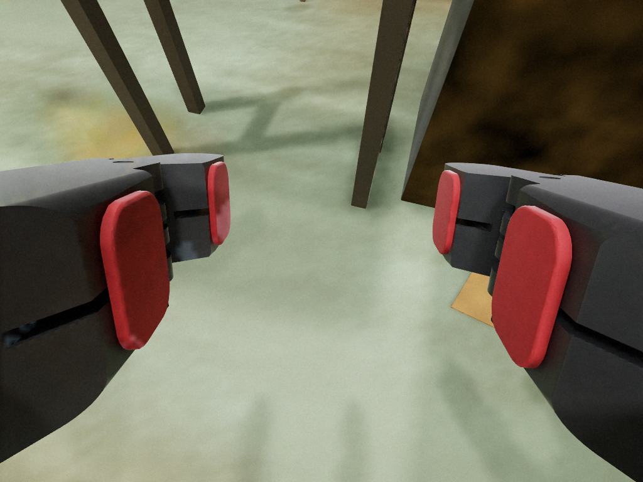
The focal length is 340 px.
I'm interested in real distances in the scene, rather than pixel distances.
Input: Please determine how far apart point x=518, y=47 and point x=569, y=329 are. Round it.
Output: They're about 0.50 m apart.
Input: Nearer to camera: point x=459, y=183, or point x=124, y=351?
Output: It's point x=124, y=351.
Input: What's the distance between point x=81, y=172 and point x=59, y=413? Round it.
Output: About 0.05 m.
Input: For this image, determine the depth of point x=569, y=329. Round it.
Output: The camera is 0.06 m from point x=569, y=329.
Input: Give the depth of point x=98, y=211 relative to the camera. Round it.
Output: Maybe 0.06 m.
Input: Please report the distance between the lens and point x=518, y=47. Round it.
Output: I'd estimate 0.43 m.
Input: whats closer to the camera point x=59, y=413 or point x=81, y=172
Output: It looks like point x=59, y=413 is nearer.
